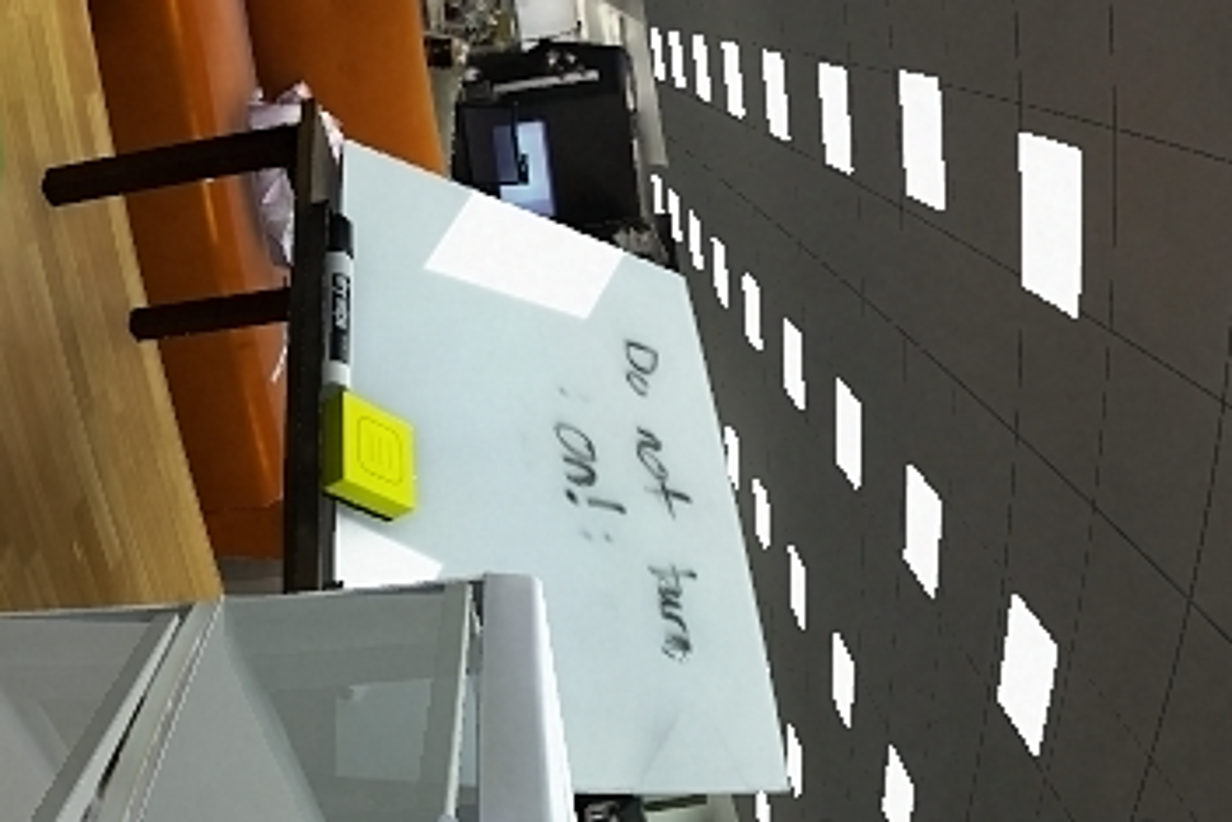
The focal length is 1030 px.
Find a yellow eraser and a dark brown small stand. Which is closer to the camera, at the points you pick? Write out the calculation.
Yellow eraser: at (355, 477), depth ≈ 47.8 cm
Dark brown small stand: at (320, 176), depth ≈ 63.0 cm
Depths: 47.8 < 63.0
Answer: yellow eraser
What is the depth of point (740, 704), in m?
0.575
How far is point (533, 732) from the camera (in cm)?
19.6
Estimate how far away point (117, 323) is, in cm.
75.7
